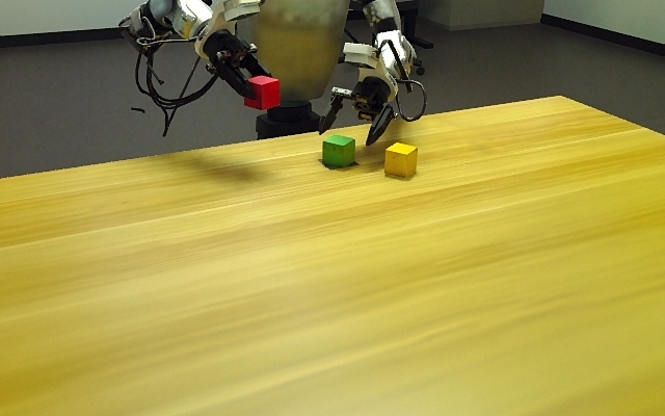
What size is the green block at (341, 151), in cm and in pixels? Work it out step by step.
True span ≈ 5.4 cm
Edge pixels: (322, 151), (355, 151)
Apparent span = 355 − 322 = 33 px
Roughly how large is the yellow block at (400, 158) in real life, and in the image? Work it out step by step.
True span ≈ 5.5 cm
Edge pixels: (399, 176), (402, 143)
Apparent span = √((402 − 399)² + (176 − 143)²) = 33 px
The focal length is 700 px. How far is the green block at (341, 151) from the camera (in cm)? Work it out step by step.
Distance = focal length × true span ÷ apparent span = 700 × 5.4 ÷ 33 = 114.5 cm
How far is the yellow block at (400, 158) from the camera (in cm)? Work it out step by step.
Distance = focal length × true span ÷ apparent span = 700 × 5.5 ÷ 33 = 116.7 cm
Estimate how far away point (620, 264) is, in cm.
86.4
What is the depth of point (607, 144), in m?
1.250
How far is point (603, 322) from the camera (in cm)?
75.1
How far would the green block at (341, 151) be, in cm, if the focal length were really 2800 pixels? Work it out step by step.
Distance = focal length × true span ÷ apparent span = 2800 × 5.4 ÷ 33 = 458.2 cm
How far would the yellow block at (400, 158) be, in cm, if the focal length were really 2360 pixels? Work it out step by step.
Distance = focal length × true span ÷ apparent span = 2360 × 5.5 ÷ 33 = 393.3 cm
